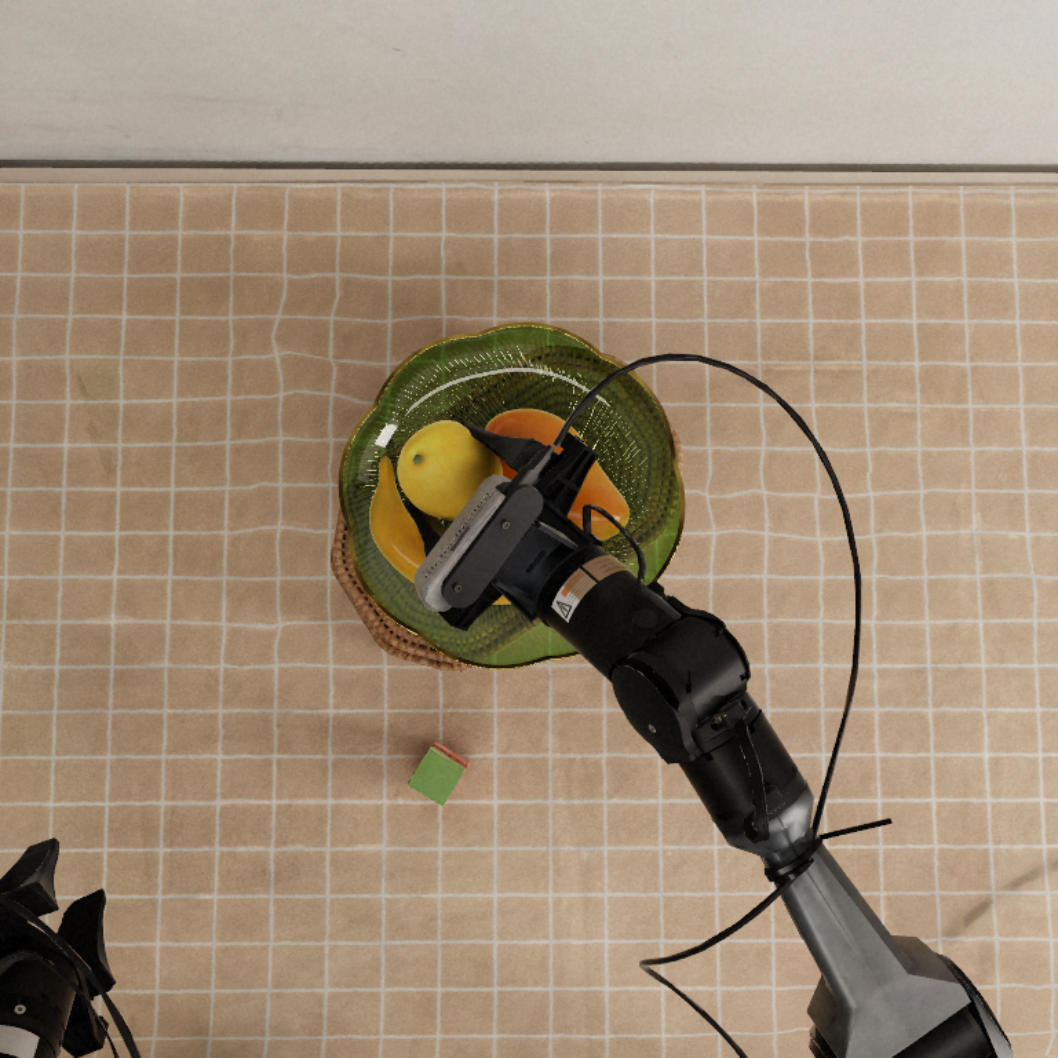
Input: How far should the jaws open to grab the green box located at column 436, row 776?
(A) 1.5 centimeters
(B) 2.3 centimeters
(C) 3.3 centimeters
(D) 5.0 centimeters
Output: C
